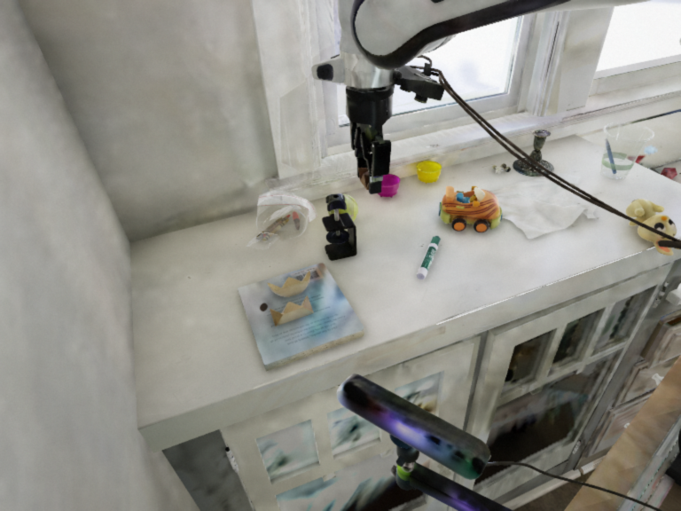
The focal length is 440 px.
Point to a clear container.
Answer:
(622, 143)

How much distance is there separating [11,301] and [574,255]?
0.826m

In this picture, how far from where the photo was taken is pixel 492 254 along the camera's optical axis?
0.821 meters

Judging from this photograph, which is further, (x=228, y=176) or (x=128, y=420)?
(x=228, y=176)

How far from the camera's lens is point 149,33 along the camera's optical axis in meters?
0.727

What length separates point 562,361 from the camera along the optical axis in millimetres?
1014

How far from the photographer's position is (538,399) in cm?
108.7

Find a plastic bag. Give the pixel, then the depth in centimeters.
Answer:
(277, 219), 85.0 centimeters

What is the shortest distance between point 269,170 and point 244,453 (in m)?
0.552

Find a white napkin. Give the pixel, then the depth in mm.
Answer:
[555,207], 891 mm

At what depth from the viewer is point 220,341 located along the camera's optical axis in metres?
0.688

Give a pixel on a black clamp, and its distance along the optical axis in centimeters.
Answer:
[344, 239], 82.0 centimeters

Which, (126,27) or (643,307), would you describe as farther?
(643,307)

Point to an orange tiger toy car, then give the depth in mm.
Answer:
(474, 208), 860 mm

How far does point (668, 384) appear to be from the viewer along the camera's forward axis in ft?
2.754

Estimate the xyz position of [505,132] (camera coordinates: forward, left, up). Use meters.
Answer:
(1.069, -0.401, 0.298)

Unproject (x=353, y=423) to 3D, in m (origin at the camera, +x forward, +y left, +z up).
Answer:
(0.831, -0.024, -0.316)

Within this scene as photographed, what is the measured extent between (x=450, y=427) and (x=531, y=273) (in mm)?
411

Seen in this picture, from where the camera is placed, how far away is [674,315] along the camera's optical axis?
113.9 centimetres

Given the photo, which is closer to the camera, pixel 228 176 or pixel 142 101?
pixel 142 101

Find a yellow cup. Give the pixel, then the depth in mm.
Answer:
[427, 170], 1063 mm

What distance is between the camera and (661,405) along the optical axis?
0.806m

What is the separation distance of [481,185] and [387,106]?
0.429 m
